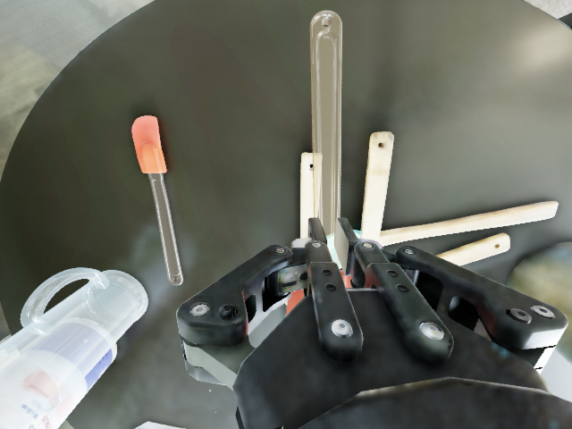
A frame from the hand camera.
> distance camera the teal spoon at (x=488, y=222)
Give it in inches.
12.1
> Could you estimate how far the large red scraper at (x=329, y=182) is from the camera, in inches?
6.7
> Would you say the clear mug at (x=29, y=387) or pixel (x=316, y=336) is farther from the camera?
clear mug at (x=29, y=387)
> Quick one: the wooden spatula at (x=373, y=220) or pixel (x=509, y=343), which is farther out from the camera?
wooden spatula at (x=373, y=220)
